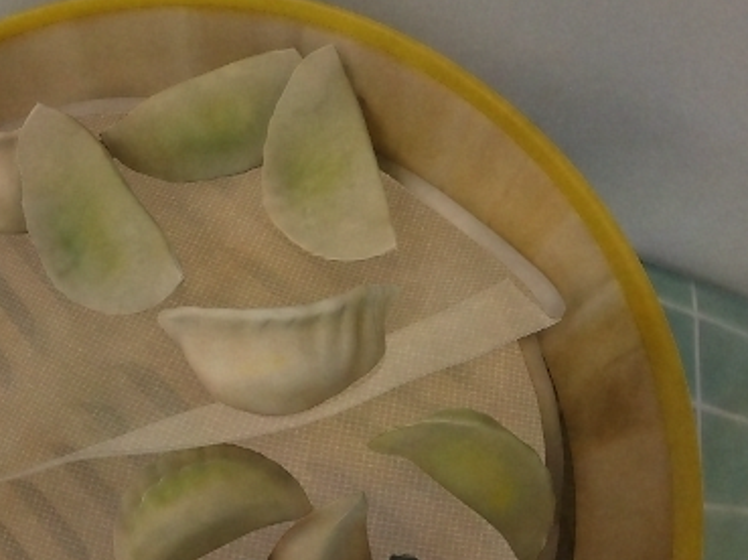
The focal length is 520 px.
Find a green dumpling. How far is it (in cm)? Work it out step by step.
Pixel: (305, 130)
Edge pixels: (261, 178), (370, 145)
Size in the image = sqrt((370 - 261)^2 + (178 - 145)^2) = 114 px
Real size ≈ 3.0 cm
Distance = focal length * real size / size in the image = 520 * 3.0 / 114 = 13.7 cm
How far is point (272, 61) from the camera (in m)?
0.13
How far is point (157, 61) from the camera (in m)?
0.14
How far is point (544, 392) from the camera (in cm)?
12.5
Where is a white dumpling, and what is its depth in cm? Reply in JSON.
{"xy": [272, 347], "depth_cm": 10.4}
